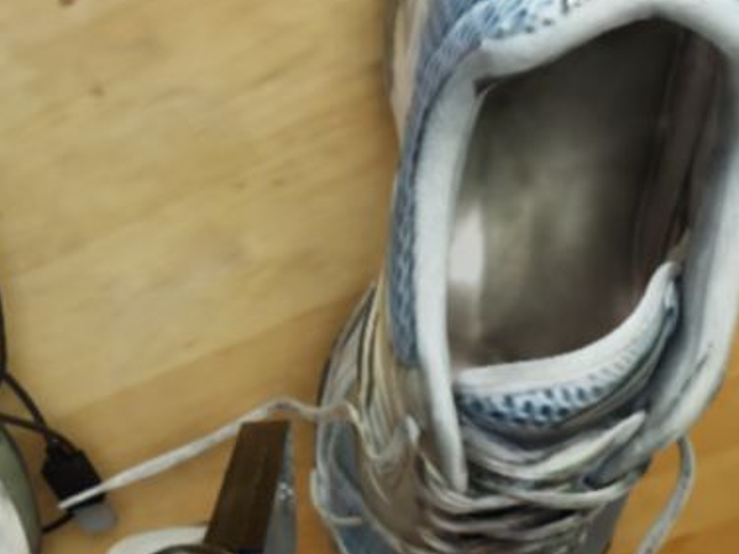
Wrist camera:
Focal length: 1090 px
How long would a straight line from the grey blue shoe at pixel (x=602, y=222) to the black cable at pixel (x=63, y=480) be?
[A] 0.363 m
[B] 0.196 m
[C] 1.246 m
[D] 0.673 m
[B] 0.196 m
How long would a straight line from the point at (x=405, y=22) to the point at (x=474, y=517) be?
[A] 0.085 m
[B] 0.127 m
[B] 0.127 m
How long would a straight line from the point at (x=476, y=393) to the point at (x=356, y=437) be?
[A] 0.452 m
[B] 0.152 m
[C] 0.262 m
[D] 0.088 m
[D] 0.088 m
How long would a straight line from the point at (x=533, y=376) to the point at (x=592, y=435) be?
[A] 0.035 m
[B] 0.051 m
[A] 0.035 m
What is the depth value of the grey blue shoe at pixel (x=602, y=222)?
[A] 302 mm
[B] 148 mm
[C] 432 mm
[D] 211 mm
[A] 302 mm
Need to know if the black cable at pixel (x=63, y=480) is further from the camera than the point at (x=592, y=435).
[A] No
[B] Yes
[B] Yes
